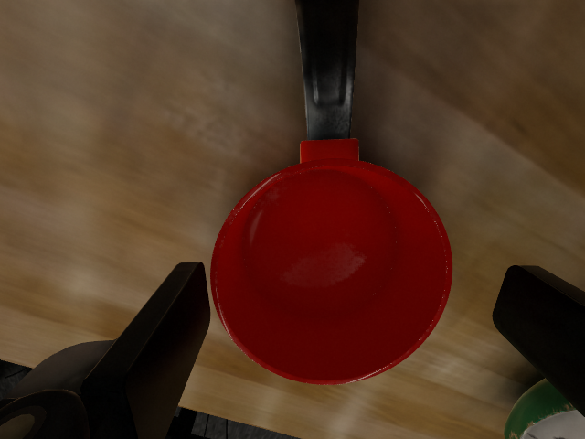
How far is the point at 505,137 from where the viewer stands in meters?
0.099

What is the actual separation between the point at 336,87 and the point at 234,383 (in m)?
0.180

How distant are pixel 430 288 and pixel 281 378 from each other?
0.125 meters

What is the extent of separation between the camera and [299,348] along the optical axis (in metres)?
0.094

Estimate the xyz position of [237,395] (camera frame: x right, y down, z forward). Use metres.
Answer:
(-0.037, 0.119, 0.171)

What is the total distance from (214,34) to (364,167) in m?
0.067

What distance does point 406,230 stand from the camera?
96 millimetres

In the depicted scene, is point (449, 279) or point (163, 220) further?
point (163, 220)

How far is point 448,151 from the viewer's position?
0.101 metres

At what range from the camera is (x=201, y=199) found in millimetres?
108

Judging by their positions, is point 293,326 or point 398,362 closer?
point 398,362

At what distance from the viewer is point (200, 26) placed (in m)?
0.082

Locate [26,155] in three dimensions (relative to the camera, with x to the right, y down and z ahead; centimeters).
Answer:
(-10.5, -2.5, 9.9)

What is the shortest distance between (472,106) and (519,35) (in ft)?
0.078

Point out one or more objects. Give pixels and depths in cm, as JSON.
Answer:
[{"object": "red measuring cup", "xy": [378, 277], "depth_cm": 11.0}]

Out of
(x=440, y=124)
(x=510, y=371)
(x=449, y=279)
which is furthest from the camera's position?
(x=510, y=371)

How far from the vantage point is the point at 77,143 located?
3.83 inches

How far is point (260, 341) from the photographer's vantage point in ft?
0.288
